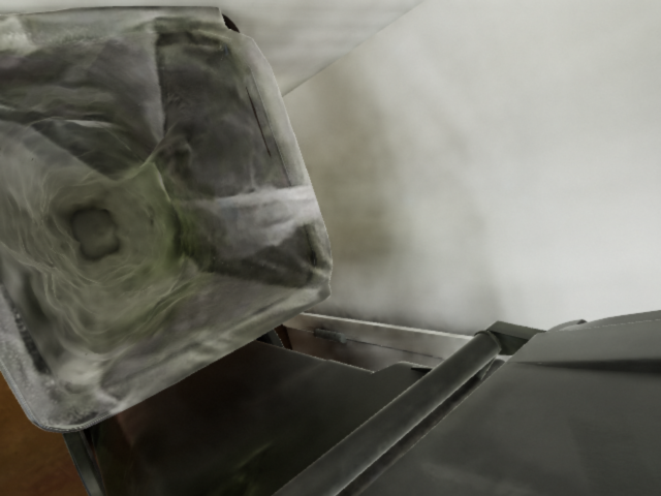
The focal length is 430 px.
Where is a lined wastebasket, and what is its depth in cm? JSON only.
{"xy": [114, 298], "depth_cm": 71.4}
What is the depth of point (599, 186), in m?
0.531
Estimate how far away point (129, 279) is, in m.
0.772
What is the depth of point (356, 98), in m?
0.808
